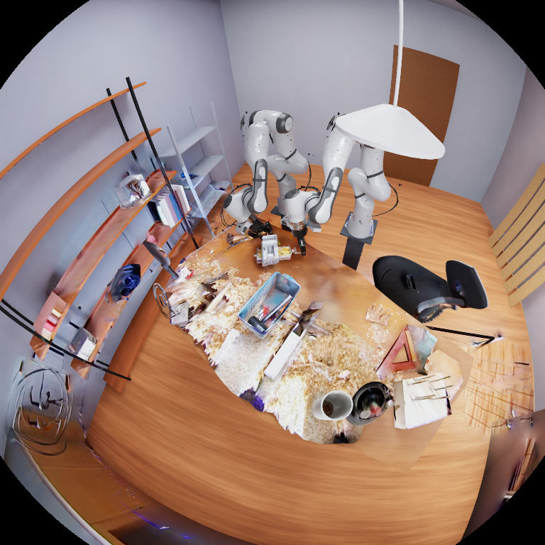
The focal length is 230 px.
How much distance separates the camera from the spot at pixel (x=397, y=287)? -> The depth is 1.294 m.
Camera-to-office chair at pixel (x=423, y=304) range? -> The camera is 1.021 m from the office chair at pixel (x=423, y=304).
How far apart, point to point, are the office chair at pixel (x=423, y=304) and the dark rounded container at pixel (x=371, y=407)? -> Best guess: 0.685 m.
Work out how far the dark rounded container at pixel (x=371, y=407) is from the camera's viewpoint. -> I'd estimate 0.621 m.
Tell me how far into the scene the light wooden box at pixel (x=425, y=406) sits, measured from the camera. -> Looks like 0.610 m.
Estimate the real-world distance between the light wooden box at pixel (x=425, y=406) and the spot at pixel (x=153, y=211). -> Roughly 2.255 m in a straight line.
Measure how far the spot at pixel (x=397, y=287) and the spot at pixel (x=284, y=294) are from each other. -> It comes to 0.771 m.
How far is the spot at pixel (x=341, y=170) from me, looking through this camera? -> Depth: 0.789 m.
